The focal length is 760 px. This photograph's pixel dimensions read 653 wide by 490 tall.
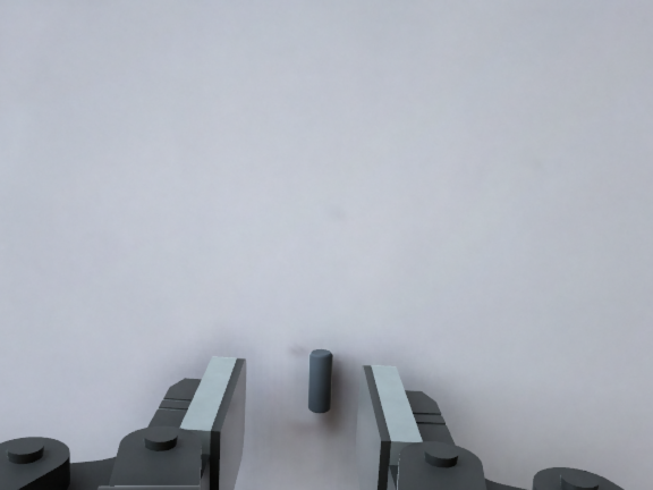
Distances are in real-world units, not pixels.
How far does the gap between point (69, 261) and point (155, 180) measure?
0.084 feet

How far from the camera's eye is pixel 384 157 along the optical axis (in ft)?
0.506

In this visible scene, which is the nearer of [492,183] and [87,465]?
[87,465]

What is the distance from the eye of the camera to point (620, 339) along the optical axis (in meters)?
0.162

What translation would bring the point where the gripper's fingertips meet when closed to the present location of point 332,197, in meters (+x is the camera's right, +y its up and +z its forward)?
(0.006, 0.044, 0.004)

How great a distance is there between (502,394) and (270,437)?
5.1 cm

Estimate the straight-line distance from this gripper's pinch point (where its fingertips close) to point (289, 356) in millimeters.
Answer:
16

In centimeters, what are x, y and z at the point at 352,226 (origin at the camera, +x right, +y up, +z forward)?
(0.5, 0.4, 15.7)

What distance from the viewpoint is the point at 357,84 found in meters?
0.151

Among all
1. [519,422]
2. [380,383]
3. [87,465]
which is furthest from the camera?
[519,422]

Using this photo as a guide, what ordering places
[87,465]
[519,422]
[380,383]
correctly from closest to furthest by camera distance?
[87,465] < [380,383] < [519,422]

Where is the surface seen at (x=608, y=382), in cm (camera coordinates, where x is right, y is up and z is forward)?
(5.9, -2.9, 16.4)

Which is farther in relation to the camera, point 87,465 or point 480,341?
point 480,341

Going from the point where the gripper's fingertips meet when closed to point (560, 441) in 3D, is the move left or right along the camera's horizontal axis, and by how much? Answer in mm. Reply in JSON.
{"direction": "right", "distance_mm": 55}

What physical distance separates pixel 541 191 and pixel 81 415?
0.358 ft

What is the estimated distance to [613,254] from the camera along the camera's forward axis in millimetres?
159

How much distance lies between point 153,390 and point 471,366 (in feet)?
0.224

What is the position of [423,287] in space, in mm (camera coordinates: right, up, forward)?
(20, -9, 160)

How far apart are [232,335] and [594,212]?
78mm

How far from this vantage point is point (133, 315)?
0.161m

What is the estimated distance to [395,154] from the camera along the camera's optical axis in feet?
0.506

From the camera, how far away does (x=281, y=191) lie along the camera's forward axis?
0.156 metres

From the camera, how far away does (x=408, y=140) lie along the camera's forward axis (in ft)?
0.504

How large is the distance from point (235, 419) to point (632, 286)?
0.085 metres

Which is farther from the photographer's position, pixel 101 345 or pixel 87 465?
pixel 101 345

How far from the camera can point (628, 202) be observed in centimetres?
15.7
